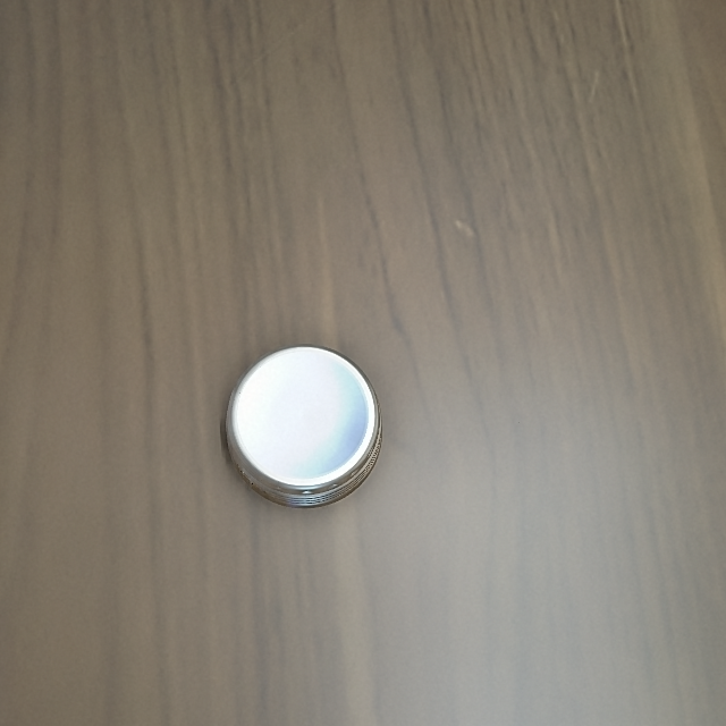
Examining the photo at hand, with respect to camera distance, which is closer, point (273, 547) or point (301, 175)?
point (273, 547)

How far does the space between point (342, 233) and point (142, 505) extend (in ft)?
0.297

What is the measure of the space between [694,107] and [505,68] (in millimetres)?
54

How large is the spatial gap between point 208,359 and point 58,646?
3.23 inches

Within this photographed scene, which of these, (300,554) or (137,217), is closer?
(300,554)

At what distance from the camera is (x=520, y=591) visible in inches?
13.87

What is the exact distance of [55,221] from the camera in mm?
379

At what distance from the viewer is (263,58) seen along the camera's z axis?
39.4cm

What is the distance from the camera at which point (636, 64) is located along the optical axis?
0.395 metres

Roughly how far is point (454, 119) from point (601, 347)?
0.251ft

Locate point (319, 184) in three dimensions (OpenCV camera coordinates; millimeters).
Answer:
(-12, -49, 383)

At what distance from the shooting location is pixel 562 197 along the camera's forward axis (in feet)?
1.257

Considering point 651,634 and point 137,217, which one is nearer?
point 651,634

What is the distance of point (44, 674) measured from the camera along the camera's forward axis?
0.344m

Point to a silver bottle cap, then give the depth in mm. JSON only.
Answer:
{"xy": [328, 446], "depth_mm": 343}

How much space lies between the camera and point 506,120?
1.278 ft

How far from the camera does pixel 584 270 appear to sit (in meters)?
0.377

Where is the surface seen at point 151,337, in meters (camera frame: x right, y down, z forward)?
(-0.056, -0.007, 0.370)
